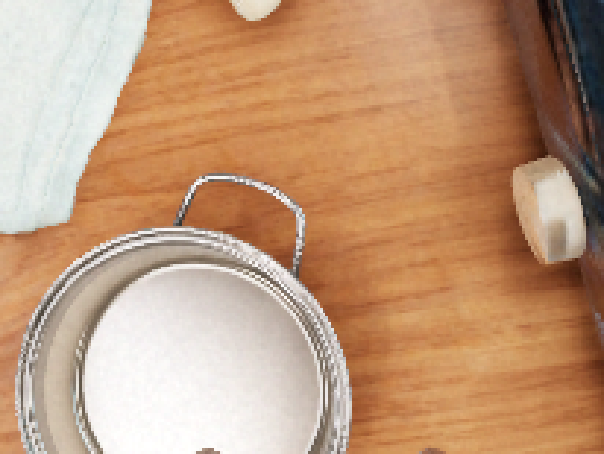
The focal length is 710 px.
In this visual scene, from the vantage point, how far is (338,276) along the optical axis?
0.22m

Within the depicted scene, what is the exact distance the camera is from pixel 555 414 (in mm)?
205

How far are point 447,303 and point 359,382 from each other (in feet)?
0.12

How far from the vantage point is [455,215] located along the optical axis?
214 millimetres

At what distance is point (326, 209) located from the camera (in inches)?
8.61

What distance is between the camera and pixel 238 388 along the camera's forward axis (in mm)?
215

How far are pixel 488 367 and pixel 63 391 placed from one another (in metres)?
0.14

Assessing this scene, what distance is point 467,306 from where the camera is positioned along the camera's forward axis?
21.1 cm

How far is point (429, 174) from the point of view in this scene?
21.6 cm

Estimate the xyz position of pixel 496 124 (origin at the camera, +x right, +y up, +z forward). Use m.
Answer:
(0.060, 0.033, 0.215)

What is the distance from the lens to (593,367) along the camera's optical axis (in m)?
0.20

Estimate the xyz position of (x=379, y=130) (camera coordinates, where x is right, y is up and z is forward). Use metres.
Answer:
(0.024, 0.030, 0.219)

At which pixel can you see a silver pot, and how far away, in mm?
[203,347], 217 mm
